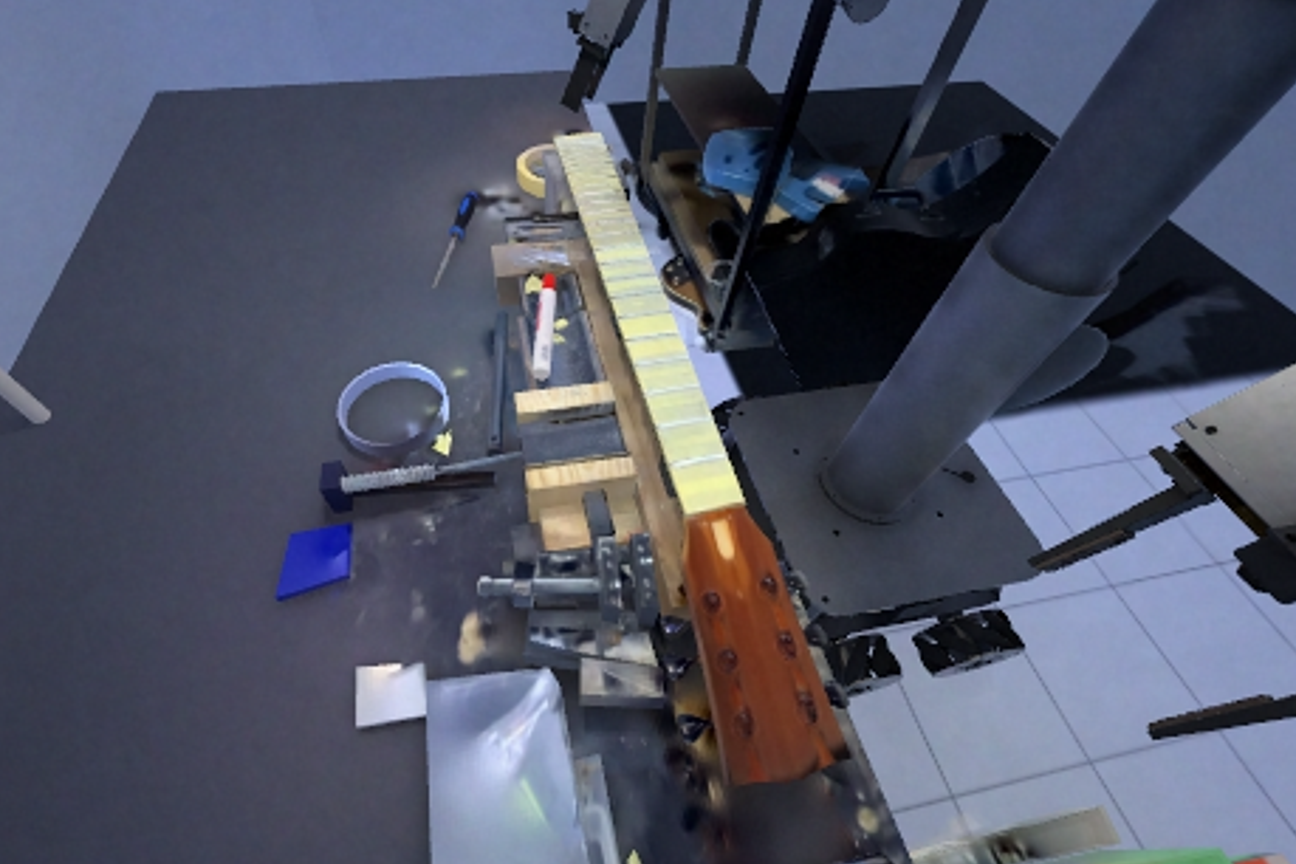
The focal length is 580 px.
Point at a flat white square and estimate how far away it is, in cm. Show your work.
Location: (396, 696)
Edges: (355, 696), (426, 696)
Size in the image = 426 - 355 = 71 px
Physical size ≈ 4.9 cm
Distance = focal length × physical size / size in the image = 580 × 4.9 / 71 = 40.0 cm
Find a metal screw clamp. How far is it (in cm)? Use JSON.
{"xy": [631, 591], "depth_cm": 43.5}
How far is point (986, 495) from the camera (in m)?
1.17
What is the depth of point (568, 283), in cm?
62.9
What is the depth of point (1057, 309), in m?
0.71
